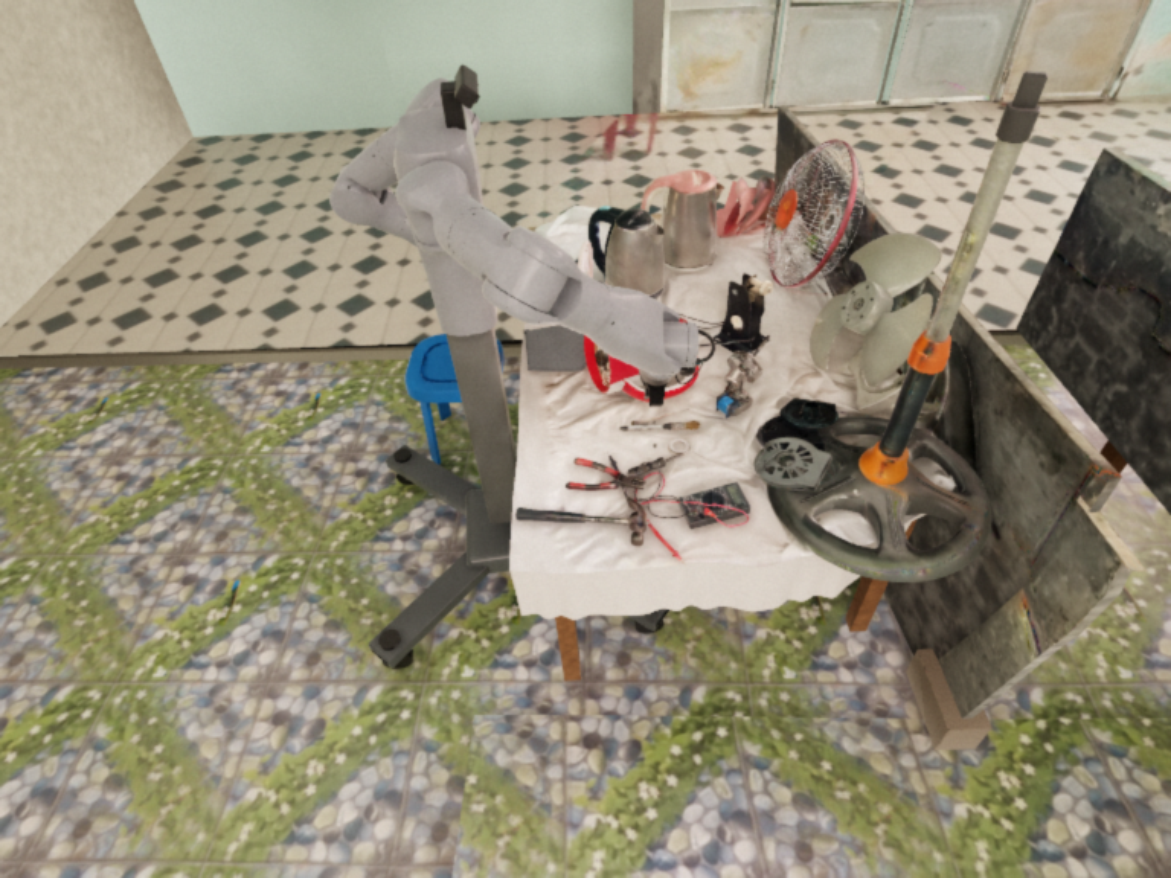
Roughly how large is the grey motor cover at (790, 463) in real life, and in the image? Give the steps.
Real size ≈ 14.6 cm
Endpoints: (761, 449), (821, 479)
Size in pixels = sqrt((821 - 761)^2 + (479 - 449)^2) = 67 px
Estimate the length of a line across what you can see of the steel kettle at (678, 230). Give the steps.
Real size ≈ 27.1 cm
Endpoints: (674, 269), (685, 170)
Size in pixels = sqrt((685 - 674)^2 + (269 - 170)^2) = 100 px
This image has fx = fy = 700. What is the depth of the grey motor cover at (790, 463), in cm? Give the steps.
Depth = focal length * real size / size in pixels = 700 * 14.6 / 67 = 152.5 cm
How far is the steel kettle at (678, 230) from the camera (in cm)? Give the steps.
Depth = focal length * real size / size in pixels = 700 * 27.1 / 100 = 189.7 cm
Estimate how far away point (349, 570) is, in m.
2.162
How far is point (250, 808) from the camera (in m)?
1.689
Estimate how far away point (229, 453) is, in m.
2.549
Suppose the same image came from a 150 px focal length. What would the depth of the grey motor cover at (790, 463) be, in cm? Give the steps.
Depth = focal length * real size / size in pixels = 150 * 14.6 / 67 = 32.7 cm
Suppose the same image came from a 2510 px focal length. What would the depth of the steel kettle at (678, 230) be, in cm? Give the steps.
Depth = focal length * real size / size in pixels = 2510 * 27.1 / 100 = 680.2 cm
